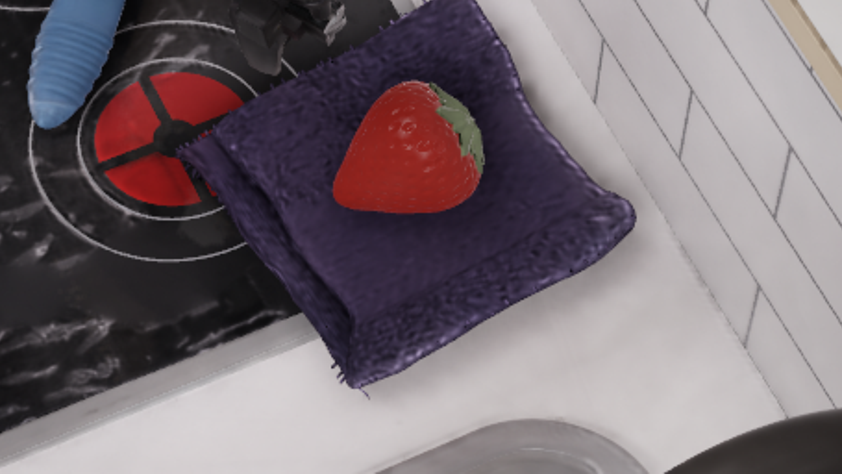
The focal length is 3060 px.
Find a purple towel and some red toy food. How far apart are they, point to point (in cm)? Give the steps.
Purple towel: at (439, 289), depth ≈ 92.5 cm
Red toy food: at (428, 141), depth ≈ 91.2 cm
Gap across the image ≈ 4.5 cm
Depth gap = 92.5 - 91.2 = 1.3 cm
Straight-line distance = √(gap across the image² + depth gap²) = √(4.5² + 1.3²) = 4.7 cm
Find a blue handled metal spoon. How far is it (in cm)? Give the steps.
Location: (60, 87)
Edge pixels: (40, 24), (107, 57)
Apparent size = √((107 - 40)² + (57 - 24)²) = 75 px
Actual size ≈ 2.4 cm
Distance = focal length · actual size / apparent size = 3060 · 2.4 / 75 = 97.9 cm
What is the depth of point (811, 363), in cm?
89.2
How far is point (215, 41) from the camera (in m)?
0.988
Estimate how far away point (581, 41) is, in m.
0.975
